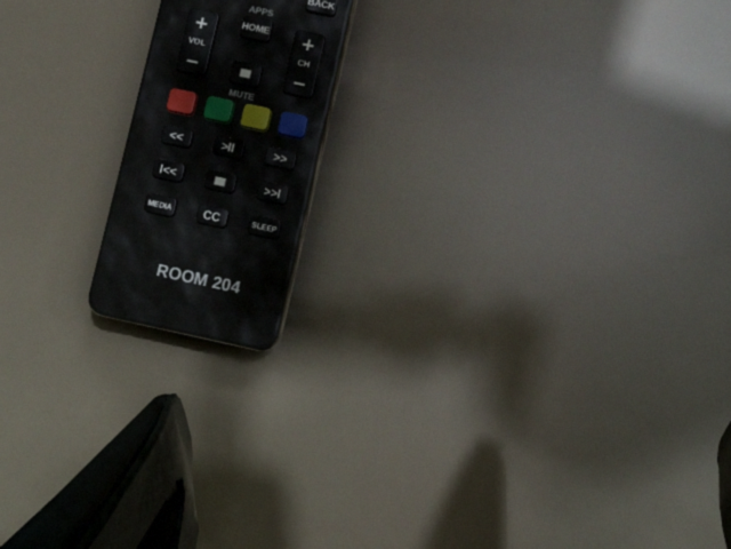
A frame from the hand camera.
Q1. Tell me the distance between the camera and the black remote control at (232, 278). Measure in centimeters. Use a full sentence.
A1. The distance from the camera to the black remote control at (232, 278) is 16.1 cm.

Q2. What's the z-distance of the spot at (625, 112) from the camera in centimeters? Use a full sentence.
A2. Relative to the camera, the spot at (625, 112) sits at a depth of 18.0 cm.

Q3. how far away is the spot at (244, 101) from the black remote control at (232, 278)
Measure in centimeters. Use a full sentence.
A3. The direct distance between the black remote control at (232, 278) and the spot at (244, 101) works out to 4.5 cm.

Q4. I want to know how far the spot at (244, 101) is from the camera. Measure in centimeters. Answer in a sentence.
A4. The distance between the camera and the spot at (244, 101) comes out to 16.4 cm.

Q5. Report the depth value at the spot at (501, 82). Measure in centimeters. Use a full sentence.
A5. In camera coordinates, the spot at (501, 82) has a depth of 18.1 cm.

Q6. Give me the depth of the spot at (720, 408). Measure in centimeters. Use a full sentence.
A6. The image puts the spot at (720, 408) at a depth of 17.3 cm.

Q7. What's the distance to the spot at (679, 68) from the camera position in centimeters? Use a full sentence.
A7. The spot at (679, 68) lies at roughly 18.1 cm from the camera.

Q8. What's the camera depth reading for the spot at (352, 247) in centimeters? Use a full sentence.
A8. Seen from the camera, the spot at (352, 247) lies at a depth of 17.7 cm.

